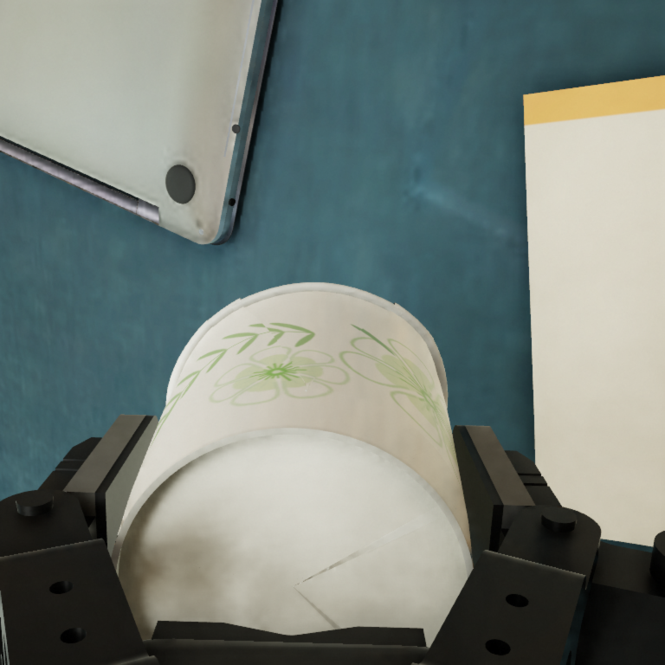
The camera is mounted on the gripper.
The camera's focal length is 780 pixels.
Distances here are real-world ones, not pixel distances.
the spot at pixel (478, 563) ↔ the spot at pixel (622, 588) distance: 27 millimetres
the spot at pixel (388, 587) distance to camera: 115 millimetres
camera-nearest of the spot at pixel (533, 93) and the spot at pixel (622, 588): the spot at pixel (622, 588)
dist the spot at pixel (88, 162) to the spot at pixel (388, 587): 292 millimetres
